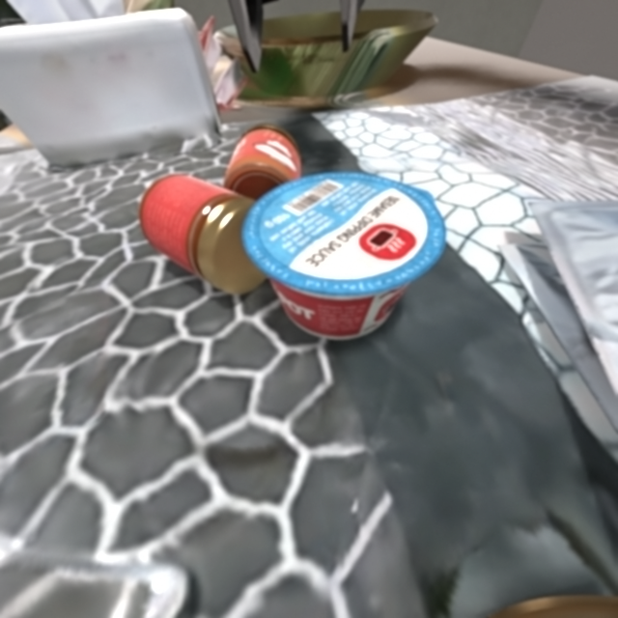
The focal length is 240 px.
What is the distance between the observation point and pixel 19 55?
18.9 centimetres

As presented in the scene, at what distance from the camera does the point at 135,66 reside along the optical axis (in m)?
0.207

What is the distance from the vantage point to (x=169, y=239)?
118 millimetres

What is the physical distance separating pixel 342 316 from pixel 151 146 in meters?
0.294

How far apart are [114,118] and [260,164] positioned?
21.0cm

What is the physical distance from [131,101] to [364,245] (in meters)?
0.284

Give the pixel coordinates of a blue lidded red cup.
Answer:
[347, 260]

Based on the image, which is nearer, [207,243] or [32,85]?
[207,243]

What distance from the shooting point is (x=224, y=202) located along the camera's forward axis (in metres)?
0.113

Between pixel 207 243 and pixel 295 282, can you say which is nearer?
pixel 295 282

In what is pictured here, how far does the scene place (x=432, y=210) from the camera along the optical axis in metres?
0.100

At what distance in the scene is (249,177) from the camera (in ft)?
0.462

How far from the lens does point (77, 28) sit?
0.190 metres

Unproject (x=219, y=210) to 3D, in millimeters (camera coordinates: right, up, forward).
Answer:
(-39, 44, 106)

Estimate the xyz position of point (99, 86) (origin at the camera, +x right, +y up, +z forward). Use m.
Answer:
(-0.183, 0.195, 0.211)

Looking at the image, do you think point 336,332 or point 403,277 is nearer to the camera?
point 403,277

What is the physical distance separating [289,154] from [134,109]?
0.626 ft

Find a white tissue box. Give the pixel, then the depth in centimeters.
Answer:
(160,68), 21.1 centimeters

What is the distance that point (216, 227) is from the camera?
0.103m
